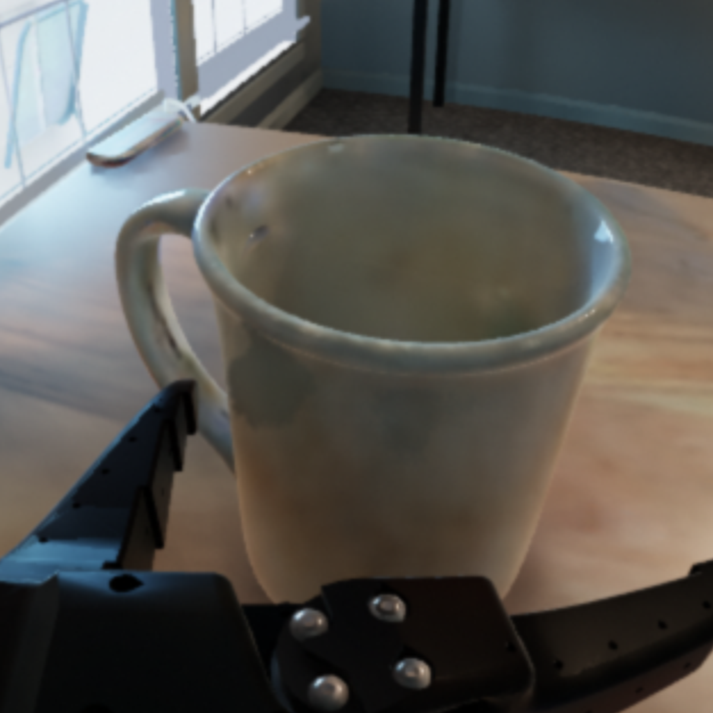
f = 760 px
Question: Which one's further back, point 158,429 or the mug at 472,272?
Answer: mug at 472,272

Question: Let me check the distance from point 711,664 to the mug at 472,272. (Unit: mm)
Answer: 116

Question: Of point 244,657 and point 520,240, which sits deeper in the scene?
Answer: point 520,240

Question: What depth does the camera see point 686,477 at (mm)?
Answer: 218

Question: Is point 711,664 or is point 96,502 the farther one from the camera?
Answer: point 711,664

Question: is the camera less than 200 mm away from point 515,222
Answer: yep

